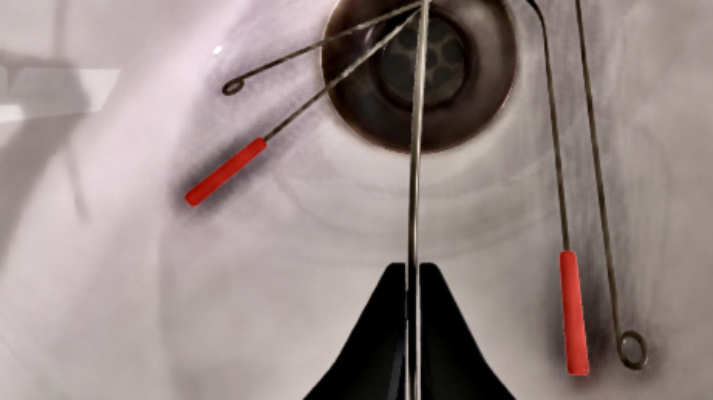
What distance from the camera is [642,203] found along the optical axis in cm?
17.2

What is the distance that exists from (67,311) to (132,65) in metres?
0.079

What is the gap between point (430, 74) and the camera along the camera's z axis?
22.3cm

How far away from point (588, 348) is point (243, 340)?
0.105 m

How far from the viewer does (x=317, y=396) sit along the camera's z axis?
69mm

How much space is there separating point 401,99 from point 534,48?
0.058 m

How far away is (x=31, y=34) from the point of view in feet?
0.529

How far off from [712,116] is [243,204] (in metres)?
0.162

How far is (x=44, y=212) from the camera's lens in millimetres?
173

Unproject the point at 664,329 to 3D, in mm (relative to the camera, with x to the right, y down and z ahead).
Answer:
(83, 34, 149)

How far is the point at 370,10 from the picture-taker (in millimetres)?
210

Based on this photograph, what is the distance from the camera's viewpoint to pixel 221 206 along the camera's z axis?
0.209m

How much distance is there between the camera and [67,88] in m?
0.175

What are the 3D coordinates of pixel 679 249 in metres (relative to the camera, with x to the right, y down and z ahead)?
(0.094, 0.013, 0.157)
